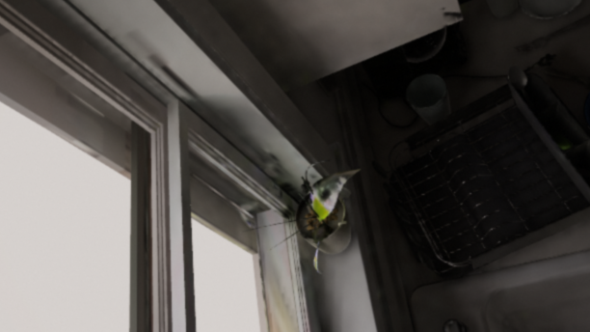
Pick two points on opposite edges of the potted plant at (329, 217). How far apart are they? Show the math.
Real size ≈ 10.2 cm
Opposite edges: (297, 206), (349, 224)
Size in the image = √((349 − 297)² + (224 − 206)²) = 55 px
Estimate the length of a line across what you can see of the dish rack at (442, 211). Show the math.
Real size ≈ 33.5 cm
Opposite edges: (448, 114), (519, 248)
Size in the image = √((519 − 448)² + (248 − 114)²) = 152 px
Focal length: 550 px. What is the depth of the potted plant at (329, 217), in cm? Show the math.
Distance from the camera = focal length × real size / size in the image = 550 × 10.2 / 55 = 102.0 cm
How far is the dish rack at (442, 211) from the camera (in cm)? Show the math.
Distance from the camera = focal length × real size / size in the image = 550 × 33.5 / 152 = 121.2 cm
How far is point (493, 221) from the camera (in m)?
1.192
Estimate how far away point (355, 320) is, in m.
1.018
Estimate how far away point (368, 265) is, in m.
1.119
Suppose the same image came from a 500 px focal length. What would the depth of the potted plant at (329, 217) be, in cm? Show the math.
Distance from the camera = focal length × real size / size in the image = 500 × 10.2 / 55 = 92.7 cm
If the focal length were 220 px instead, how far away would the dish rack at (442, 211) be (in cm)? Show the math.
Distance from the camera = focal length × real size / size in the image = 220 × 33.5 / 152 = 48.5 cm
